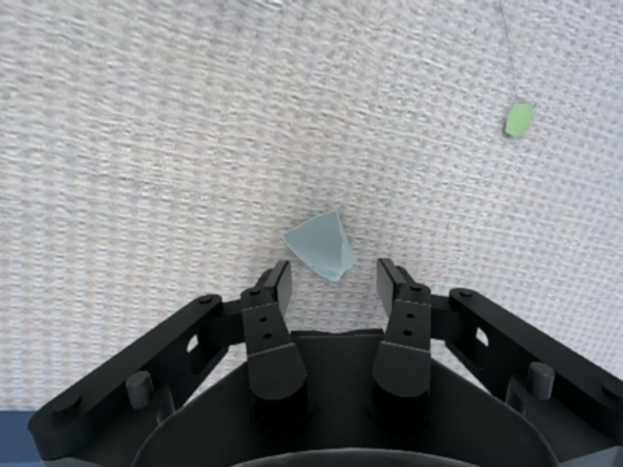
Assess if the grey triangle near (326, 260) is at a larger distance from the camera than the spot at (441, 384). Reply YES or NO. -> YES
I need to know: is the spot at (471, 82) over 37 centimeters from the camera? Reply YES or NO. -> NO
